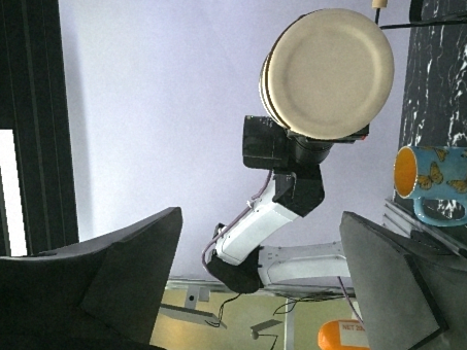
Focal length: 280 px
Prompt: Distance the end effector must still advance to come level with the cup at <341, 60>?
Response: 56 millimeters

Prompt: how far are the fingertips from the blue cup at <422, 182>?
Response: 377 millimeters

Prompt: How far must the arm move sideways so the gripper is aligned with the cup at <341, 60>?
Response: 40 millimeters right

Prompt: How far does the surface at <331, 131> sit from the gripper fingertips?
Response: 56 millimeters

